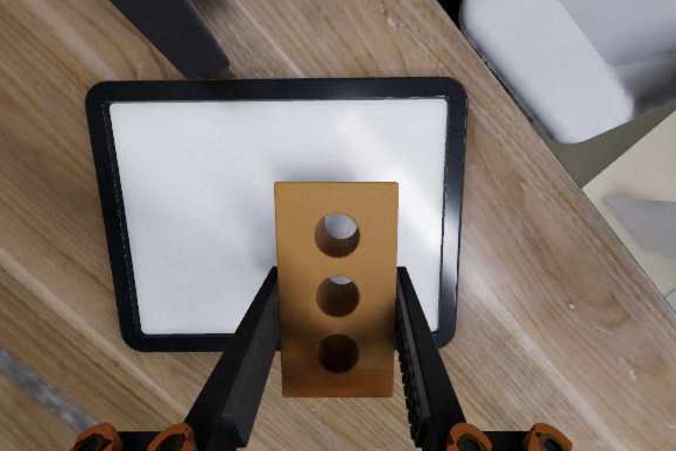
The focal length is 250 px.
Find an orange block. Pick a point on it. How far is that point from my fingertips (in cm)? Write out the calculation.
Where the fingertips would meet: at (339, 279), depth ≈ 13.1 cm
Orange block: at (328, 330), depth ≈ 11.1 cm
Ahead = object depth - fingertip depth = 11.1 - 13.1 = -2.0 cm
Right of the fingertips ≈ -0.4 cm
Down from the fingertips ≈ 1.8 cm
Total distance = √(ahead² + right² + down²) = √((-2.0)² + (-0.4)² + 1.8²) = 2.7 cm
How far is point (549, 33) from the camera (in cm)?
34.3
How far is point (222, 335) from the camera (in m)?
0.208
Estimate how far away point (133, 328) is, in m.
0.205
